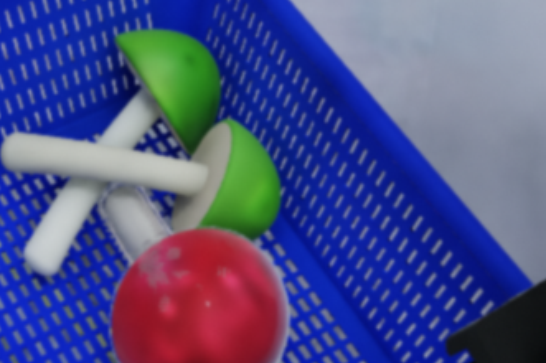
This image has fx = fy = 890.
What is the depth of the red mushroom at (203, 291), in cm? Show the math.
Actual span ≈ 8.2 cm
Edge pixels: (112, 300), (283, 284)
Span in pixels = sqrt((283 - 112)^2 + (300 - 284)^2) = 172 px
Distance from the camera = focal length * actual span / span in pixels = 890 * 8.2 / 172 = 42.4 cm
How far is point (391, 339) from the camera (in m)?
0.460
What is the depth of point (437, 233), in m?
0.404
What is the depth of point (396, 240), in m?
0.430
